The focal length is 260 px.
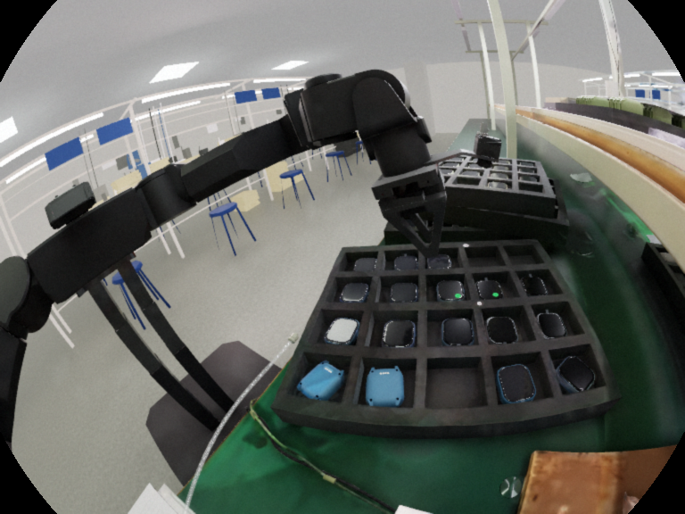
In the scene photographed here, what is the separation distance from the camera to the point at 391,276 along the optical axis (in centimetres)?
38.3

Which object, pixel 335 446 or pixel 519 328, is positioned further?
pixel 519 328

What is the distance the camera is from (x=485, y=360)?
0.744ft

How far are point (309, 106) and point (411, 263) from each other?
277 millimetres

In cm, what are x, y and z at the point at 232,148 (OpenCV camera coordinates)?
(-20.8, -20.5, 44.2)

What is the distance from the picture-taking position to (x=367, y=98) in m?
0.21

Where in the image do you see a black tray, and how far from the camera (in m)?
(548, 229), 0.354 m

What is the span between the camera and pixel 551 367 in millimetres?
191

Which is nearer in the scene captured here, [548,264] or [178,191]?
[548,264]

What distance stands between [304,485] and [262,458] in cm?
5.5

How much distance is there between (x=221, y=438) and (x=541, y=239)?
3.474ft

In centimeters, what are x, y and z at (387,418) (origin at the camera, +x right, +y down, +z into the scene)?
(4.0, 14.2, 20.1)

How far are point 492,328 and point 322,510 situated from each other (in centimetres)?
26.2

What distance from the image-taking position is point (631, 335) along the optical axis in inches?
7.74

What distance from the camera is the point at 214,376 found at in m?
0.95

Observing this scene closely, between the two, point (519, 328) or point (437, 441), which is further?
point (519, 328)

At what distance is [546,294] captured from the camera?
28.4 cm

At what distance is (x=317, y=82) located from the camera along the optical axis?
9.09 inches
